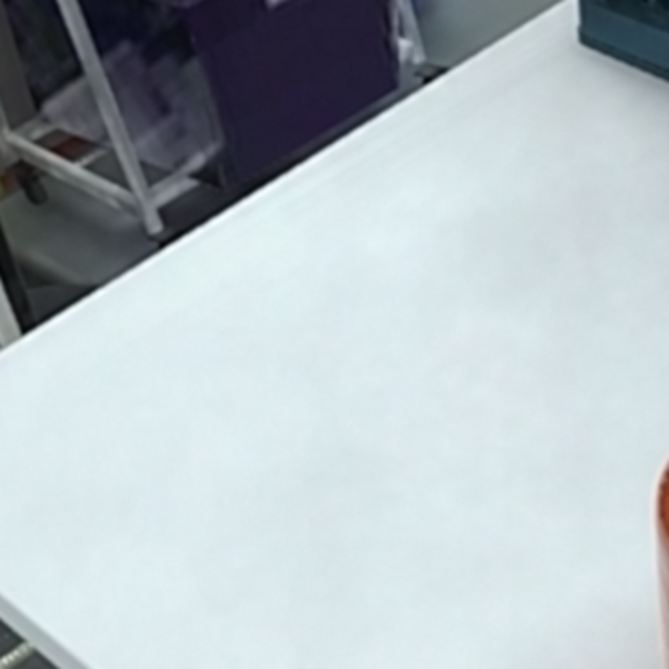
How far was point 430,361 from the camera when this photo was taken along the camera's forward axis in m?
0.54

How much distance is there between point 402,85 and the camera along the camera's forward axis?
241.2cm

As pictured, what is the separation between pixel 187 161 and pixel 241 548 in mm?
1604

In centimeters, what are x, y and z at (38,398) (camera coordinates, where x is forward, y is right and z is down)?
(55.4, -10.8, 2.4)

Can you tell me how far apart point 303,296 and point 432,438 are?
4.10 inches

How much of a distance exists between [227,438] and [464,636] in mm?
128

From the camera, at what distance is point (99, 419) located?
539 millimetres

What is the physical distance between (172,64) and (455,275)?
56.18 inches

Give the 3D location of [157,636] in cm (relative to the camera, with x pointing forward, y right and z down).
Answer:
(44.7, -5.3, 9.0)

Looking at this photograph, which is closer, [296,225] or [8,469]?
[8,469]

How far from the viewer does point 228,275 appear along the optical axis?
1.973 feet

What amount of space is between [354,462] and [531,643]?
0.10 meters

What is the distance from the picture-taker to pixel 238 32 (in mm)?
1926

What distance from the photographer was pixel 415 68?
2451 millimetres

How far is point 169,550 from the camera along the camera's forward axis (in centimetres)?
47.7

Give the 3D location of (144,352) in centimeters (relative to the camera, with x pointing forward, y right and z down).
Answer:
(56.8, -7.1, 0.7)

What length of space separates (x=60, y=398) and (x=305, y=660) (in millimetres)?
168

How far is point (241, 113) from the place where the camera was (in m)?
1.98

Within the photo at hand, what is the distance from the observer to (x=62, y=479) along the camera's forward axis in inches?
20.26
